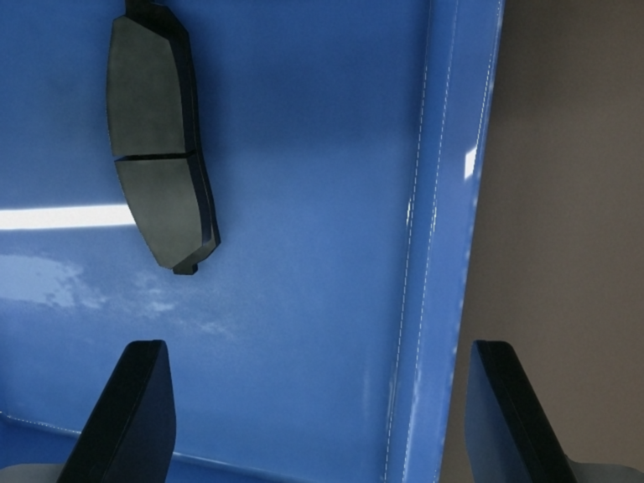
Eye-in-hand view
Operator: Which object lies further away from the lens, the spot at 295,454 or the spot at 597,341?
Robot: the spot at 295,454
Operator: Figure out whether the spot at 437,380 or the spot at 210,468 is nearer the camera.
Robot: the spot at 437,380
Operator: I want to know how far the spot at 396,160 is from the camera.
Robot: approx. 24.0 cm
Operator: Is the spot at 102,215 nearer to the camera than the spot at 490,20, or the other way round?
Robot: the spot at 490,20
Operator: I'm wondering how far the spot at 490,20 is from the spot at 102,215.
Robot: approx. 18.6 cm
